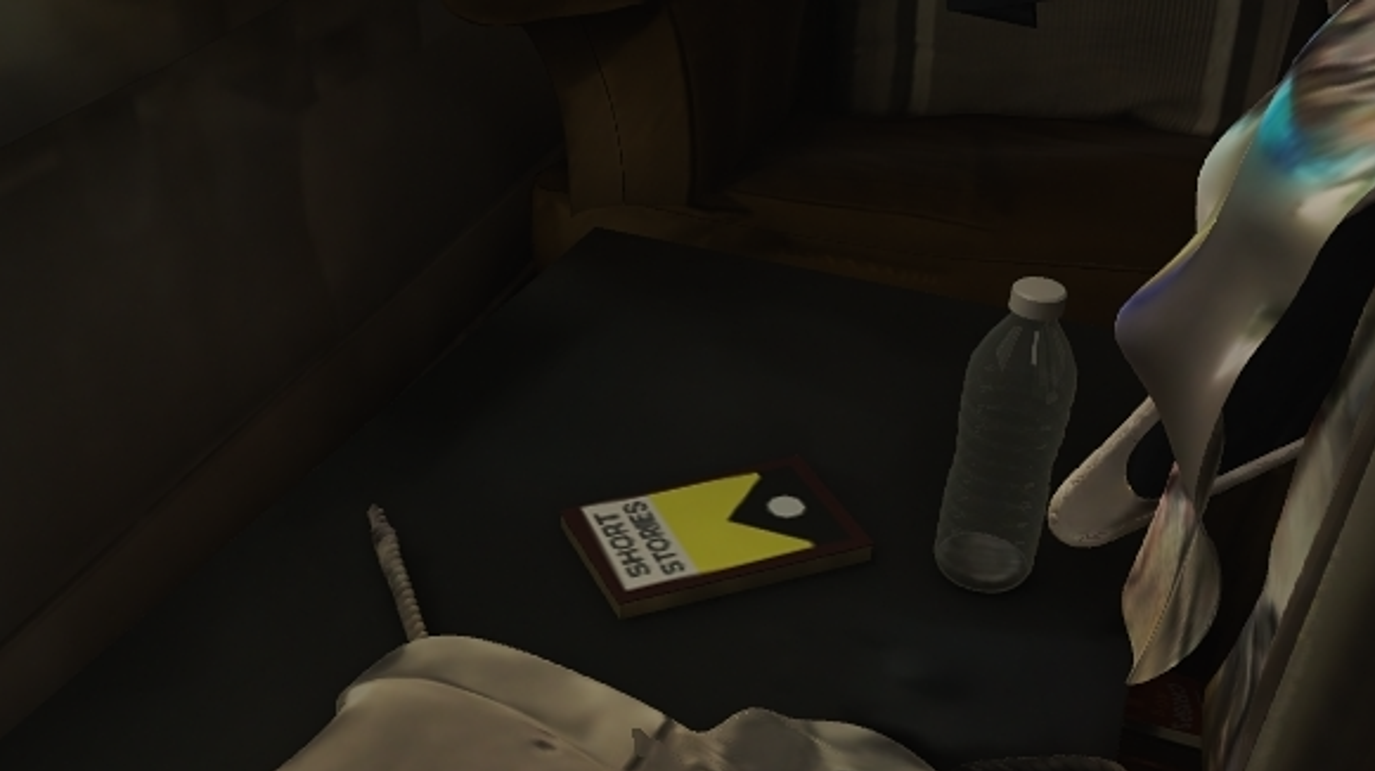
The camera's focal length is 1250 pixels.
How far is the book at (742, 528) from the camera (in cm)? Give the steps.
True span ≈ 17.9 cm
Edges: (587, 565), (842, 505)
Span in the image = sqrt((842 - 587)^2 + (565 - 505)^2) = 262 px
Distance = focal length * true span / span in the image = 1250 * 17.9 / 262 = 85.4 cm
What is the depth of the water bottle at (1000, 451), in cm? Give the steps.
True span ≈ 5.6 cm
Edges: (956, 443), (1052, 462)
Span in the image = sqrt((1052 - 956)^2 + (462 - 443)^2) = 98 px
Distance = focal length * true span / span in the image = 1250 * 5.6 / 98 = 71.4 cm
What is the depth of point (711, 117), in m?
1.29
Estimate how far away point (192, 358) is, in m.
1.35
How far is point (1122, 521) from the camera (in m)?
0.61
